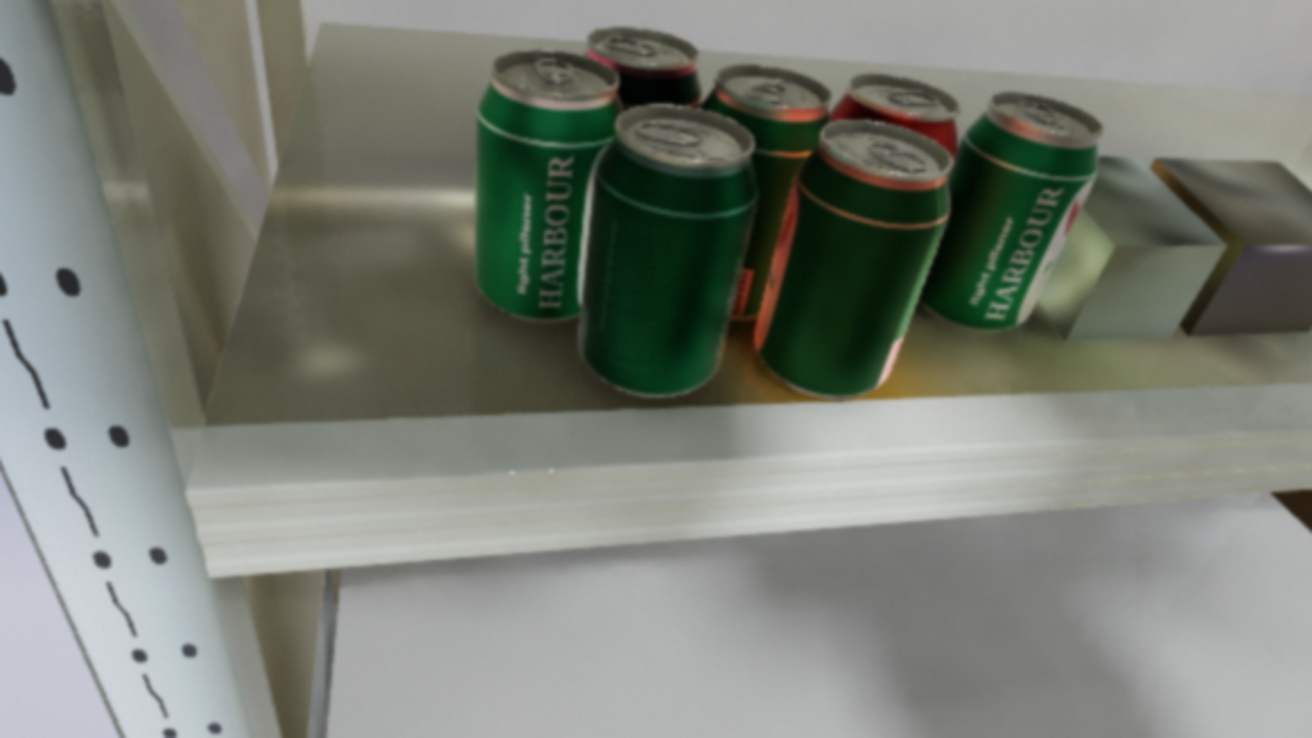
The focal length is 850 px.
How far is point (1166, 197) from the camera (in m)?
0.491
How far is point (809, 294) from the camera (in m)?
0.356
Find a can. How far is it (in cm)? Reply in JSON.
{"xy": [631, 303], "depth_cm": 33.7}
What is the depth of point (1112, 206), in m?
0.468
